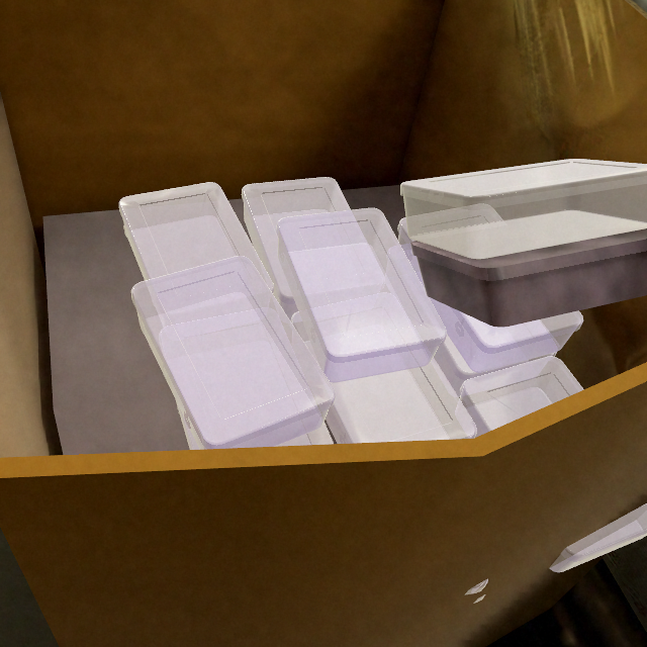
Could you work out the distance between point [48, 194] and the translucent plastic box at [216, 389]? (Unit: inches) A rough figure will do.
Around 13 inches.
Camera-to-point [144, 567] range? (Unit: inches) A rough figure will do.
Looks like 11 inches.
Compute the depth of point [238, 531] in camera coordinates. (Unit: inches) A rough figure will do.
I'd estimate 10 inches.
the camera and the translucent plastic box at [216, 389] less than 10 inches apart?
no
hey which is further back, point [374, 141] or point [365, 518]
Point [374, 141] lies farther out.
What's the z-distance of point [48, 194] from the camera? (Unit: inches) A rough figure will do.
Roughly 27 inches.
